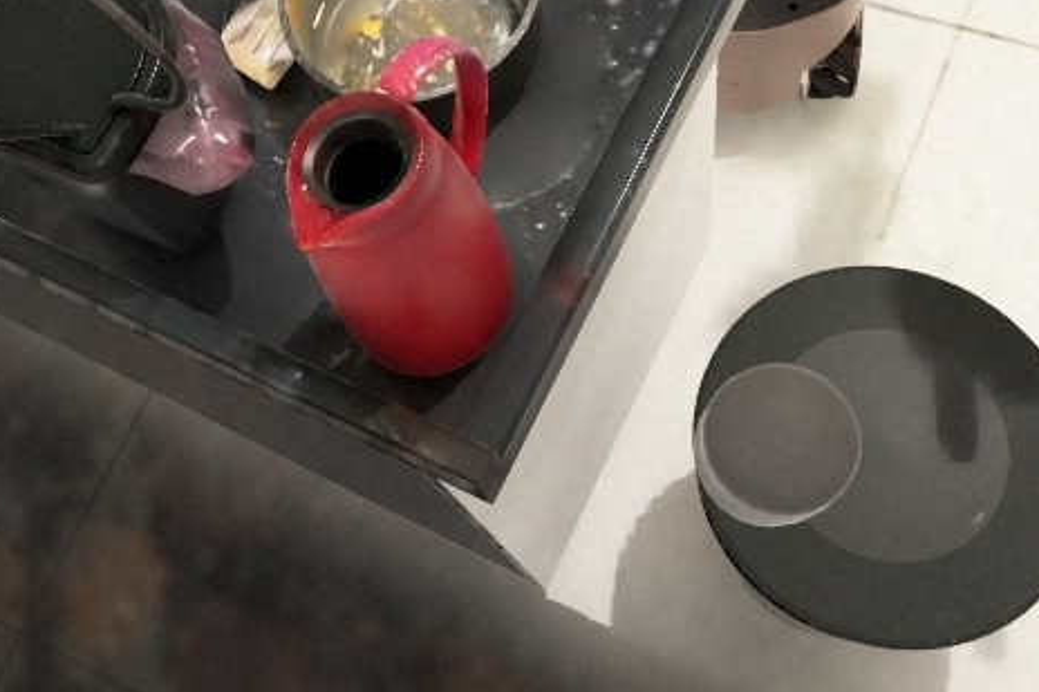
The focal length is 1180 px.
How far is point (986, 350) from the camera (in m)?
1.08
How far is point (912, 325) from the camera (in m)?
1.10
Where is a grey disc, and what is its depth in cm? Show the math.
Position in the image: (796, 464)
Edge pixels: (702, 481), (850, 407)
Size in the image = √((850 − 702)² + (481 − 407)²) = 165 px
Physical size ≈ 6.5 cm
Distance from the camera = focal length × physical size ÷ size in the image = 1180 × 6.5 ÷ 165 = 46.5 cm
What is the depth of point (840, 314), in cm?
111.7
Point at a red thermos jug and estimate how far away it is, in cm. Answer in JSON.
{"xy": [359, 189], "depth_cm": 68.3}
